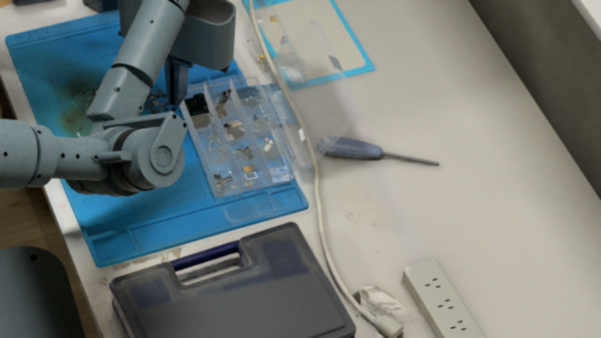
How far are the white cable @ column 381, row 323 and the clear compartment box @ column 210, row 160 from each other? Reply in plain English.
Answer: ~0.34 meters
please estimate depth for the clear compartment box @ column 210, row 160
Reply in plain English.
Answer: The depth is 2.35 meters.
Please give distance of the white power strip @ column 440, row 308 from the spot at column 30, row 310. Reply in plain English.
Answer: I get 0.82 meters.
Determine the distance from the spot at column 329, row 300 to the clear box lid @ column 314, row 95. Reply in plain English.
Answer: Roughly 0.33 meters.
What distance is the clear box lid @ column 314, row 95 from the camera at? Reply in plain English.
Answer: Its depth is about 2.36 meters.
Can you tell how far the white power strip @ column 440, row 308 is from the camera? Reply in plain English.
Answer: It's about 2.19 meters away.
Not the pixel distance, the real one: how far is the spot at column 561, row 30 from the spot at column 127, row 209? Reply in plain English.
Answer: Approximately 0.64 meters.
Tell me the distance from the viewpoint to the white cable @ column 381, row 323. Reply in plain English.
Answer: I'd estimate 2.18 meters.
